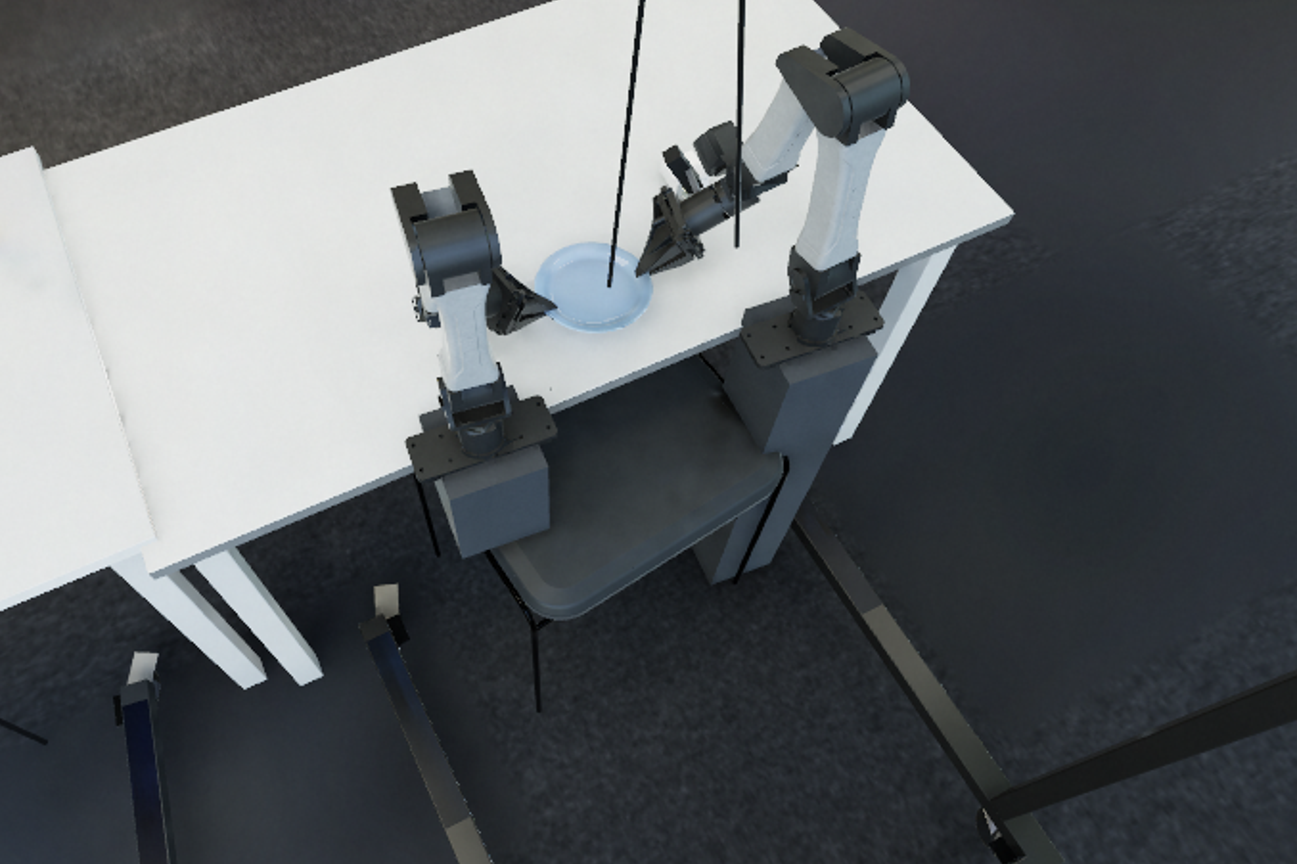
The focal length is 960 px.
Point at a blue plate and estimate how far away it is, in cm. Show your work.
Pixel: (596, 309)
Edges: (534, 287), (653, 287)
Size in pixels = 653 - 534 = 119 px
Actual size: about 17.5 cm
Depth = focal length * actual size / size in pixels = 960 * 17.5 / 119 = 141.2 cm
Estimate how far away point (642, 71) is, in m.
1.70
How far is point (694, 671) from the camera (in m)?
1.95
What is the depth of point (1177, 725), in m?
1.18
